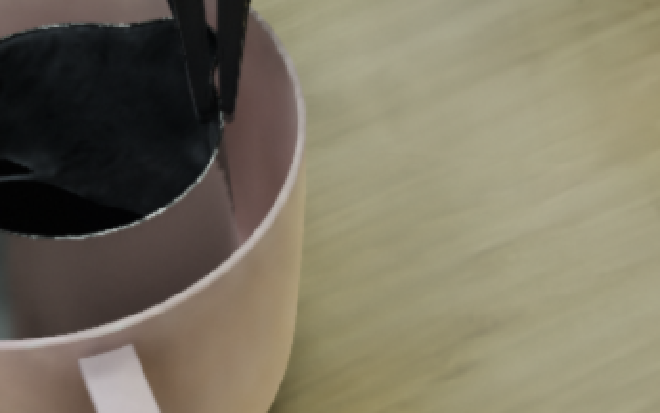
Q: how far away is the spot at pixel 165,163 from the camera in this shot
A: 59.4 cm
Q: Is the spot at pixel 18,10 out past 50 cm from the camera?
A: yes
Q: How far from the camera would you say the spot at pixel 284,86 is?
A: 55.8 cm
